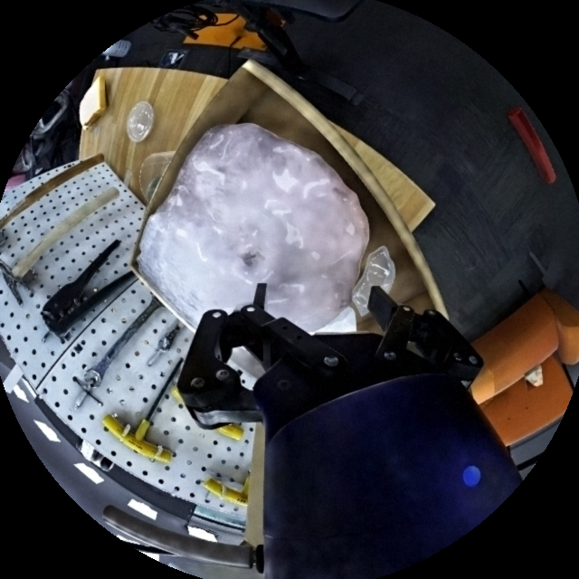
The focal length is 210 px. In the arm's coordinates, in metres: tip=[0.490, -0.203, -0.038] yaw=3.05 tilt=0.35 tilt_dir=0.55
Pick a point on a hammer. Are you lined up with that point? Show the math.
Hammer: pixel (108, 196)
Spot straight below the gripper: (322, 271)
Gap right in the image ≈ -0.386 m
Gap up in the image ≈ 0.075 m
Image right, in the arm's axes = (cos(yaw), sin(yaw)) = (cos(3.05), sin(3.05)) = (-0.996, 0.091)
Image up, in the arm's axes = (-sin(yaw), cos(yaw)) = (-0.091, -0.996)
Move = gap right × image right + gap up × image up = -0.386 × (-0.996, 0.091) + 0.075 × (-0.091, -0.996) = (0.378, -0.110) m
Goal = tip + move = (0.490, -0.203) + (0.378, -0.110) = (0.868, -0.313) m
Length of the move = √(0.378² + (-0.110)²) = 0.394 m
Lined up (within 0.02 m)? 0.394 ≥ 0.02, so no
